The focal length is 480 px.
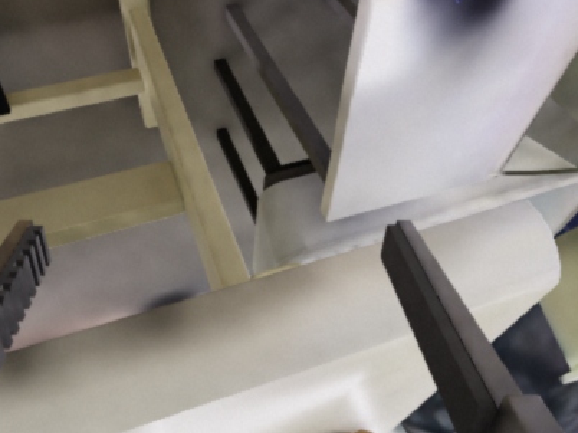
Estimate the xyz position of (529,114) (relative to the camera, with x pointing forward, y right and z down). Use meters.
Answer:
(0.669, 0.310, -0.139)

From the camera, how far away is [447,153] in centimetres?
66.7

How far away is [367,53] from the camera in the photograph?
46.6 centimetres

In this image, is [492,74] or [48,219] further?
[48,219]

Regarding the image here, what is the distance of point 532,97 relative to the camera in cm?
63.9

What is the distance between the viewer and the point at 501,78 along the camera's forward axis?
0.582 meters

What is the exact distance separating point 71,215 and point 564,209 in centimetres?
82.1

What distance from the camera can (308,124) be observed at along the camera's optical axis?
0.739 meters

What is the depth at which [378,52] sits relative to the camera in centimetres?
47.1

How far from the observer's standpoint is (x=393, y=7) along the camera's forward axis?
0.434m

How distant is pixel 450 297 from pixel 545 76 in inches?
23.69

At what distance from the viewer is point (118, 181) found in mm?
665

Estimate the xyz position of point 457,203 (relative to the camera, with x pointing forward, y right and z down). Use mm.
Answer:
(766, 249, -25)

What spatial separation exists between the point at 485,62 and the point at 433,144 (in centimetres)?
12.1

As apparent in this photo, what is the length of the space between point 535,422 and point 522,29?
0.540 metres

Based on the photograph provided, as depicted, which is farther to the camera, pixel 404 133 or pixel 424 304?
pixel 404 133

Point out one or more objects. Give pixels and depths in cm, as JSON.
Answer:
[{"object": "white bench", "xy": [416, 134], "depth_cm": 60.4}]

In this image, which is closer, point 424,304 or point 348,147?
point 424,304
